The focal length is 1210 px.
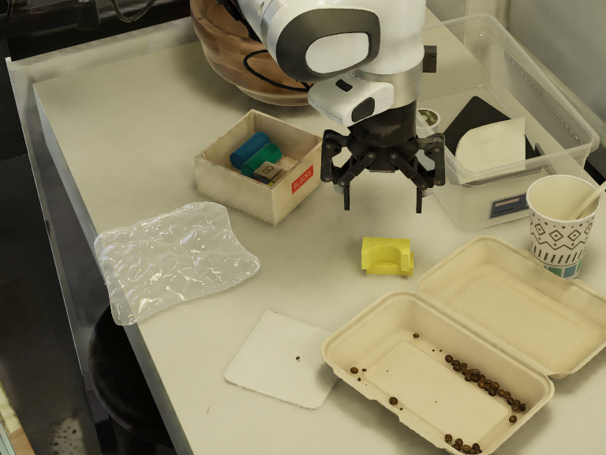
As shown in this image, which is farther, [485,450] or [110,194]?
[110,194]

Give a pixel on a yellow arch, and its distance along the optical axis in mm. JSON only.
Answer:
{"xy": [377, 246], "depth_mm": 1521}

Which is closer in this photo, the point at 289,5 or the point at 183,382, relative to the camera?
the point at 289,5

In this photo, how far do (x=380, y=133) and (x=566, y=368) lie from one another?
34.8cm

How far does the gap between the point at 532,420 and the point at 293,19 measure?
1.701 feet

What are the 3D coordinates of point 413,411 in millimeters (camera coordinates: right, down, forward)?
(124, 208, 1368)

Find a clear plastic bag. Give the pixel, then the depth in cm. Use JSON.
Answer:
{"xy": [141, 260], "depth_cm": 153.8}

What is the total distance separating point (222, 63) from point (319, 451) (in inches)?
25.71

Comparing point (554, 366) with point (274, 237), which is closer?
point (554, 366)

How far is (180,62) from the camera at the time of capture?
193.6 centimetres

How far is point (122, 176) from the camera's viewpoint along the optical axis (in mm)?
1721

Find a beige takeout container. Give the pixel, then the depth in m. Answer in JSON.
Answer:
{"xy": [501, 330], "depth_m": 1.450}

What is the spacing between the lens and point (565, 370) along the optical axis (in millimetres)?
1402

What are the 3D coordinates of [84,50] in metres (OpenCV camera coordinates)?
(-0.353, -0.284, 1.958)

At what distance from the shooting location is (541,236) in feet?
4.82

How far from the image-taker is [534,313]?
1471 millimetres

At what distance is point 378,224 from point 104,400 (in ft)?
1.72

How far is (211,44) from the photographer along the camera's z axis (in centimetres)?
173.6

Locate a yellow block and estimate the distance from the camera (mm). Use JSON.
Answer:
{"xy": [392, 271], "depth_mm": 1538}

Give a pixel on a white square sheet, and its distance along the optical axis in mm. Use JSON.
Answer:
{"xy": [264, 350], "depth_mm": 1451}

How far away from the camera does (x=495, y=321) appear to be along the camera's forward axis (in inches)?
57.53

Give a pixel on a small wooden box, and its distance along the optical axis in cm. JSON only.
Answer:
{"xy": [304, 178], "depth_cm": 164.3}

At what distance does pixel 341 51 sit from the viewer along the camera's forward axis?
124.2 centimetres
